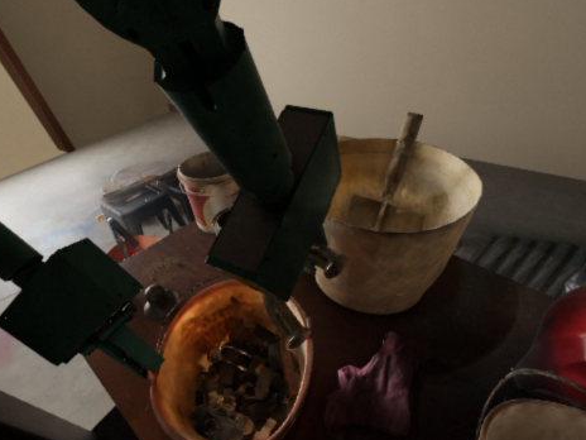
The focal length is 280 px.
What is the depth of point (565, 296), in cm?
47.7
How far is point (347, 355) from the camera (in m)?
0.573
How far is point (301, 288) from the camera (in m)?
0.699
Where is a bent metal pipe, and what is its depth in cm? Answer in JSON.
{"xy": [283, 324], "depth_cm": 35.6}
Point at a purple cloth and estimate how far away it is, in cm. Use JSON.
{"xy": [376, 410], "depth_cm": 47.1}
